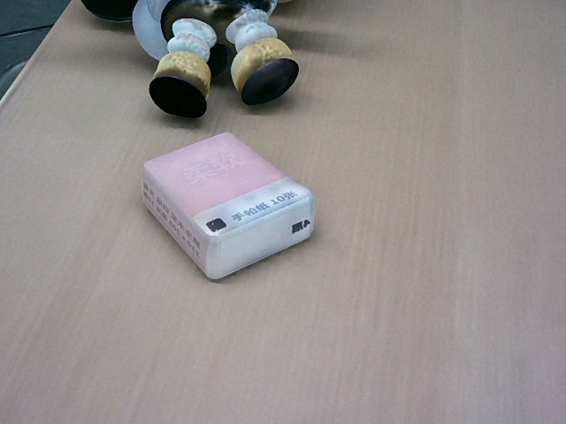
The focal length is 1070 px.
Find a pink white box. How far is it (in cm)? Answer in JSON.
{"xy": [235, 215], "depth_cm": 49.2}
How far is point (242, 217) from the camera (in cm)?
49.1
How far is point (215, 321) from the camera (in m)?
0.470
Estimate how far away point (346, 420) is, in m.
0.427
